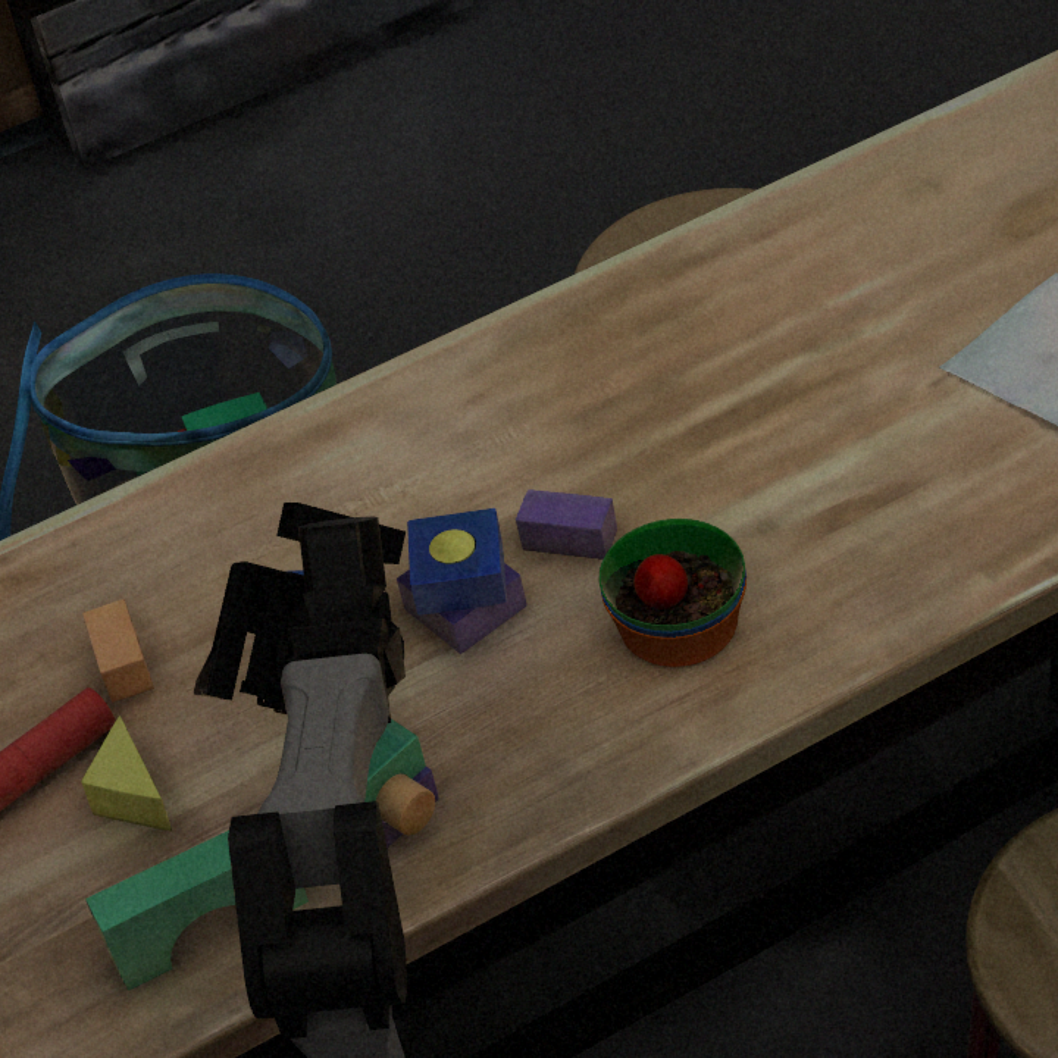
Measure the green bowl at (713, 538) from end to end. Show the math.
Physical size: about 11.8 cm
Edge pixels: (599, 575), (744, 575)
Size in pixels = 744 - 599 = 145 px
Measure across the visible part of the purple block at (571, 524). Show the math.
Physical size: about 8.8 cm
Edge pixels: (516, 518), (616, 530)
Size in pixels = sqrt((616 - 516)^2 + (530 - 518)^2) = 101 px
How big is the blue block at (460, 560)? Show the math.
Physical size: about 7.8 cm
Edge pixels: (410, 568), (503, 555)
Size in pixels = sqrt((503 - 410)^2 + (568 - 555)^2) = 94 px
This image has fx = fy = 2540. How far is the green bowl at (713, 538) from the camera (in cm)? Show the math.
Depth = focal length * physical size / size in pixels = 2540 * 11.8 / 145 = 206.7 cm
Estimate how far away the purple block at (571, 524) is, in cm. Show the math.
Depth = focal length * physical size / size in pixels = 2540 * 8.8 / 101 = 221.3 cm
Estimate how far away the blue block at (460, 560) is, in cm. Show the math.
Depth = focal length * physical size / size in pixels = 2540 * 7.8 / 94 = 210.8 cm
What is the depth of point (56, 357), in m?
2.572
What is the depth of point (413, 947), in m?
1.938
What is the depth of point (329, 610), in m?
1.761
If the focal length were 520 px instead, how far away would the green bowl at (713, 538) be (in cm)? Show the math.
Depth = focal length * physical size / size in pixels = 520 * 11.8 / 145 = 42.3 cm
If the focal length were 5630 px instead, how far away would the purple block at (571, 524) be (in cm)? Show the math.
Depth = focal length * physical size / size in pixels = 5630 * 8.8 / 101 = 490.5 cm
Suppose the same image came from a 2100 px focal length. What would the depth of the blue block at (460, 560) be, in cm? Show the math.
Depth = focal length * physical size / size in pixels = 2100 * 7.8 / 94 = 174.3 cm
